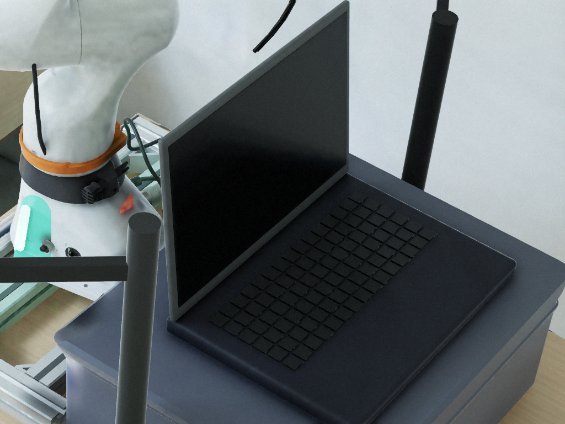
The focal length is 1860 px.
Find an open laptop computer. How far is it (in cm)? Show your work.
Location: (385, 287)
Edges: (209, 101), (415, 375)
Size in the image = √((415 - 209)² + (375 - 101)²) = 343 px
Real size ≈ 37.5 cm
Depth = focal length · real size / size in the image = 1860 · 37.5 / 343 = 203.4 cm
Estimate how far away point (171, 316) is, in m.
2.043
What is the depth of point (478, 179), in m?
2.771
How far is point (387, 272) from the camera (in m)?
2.143
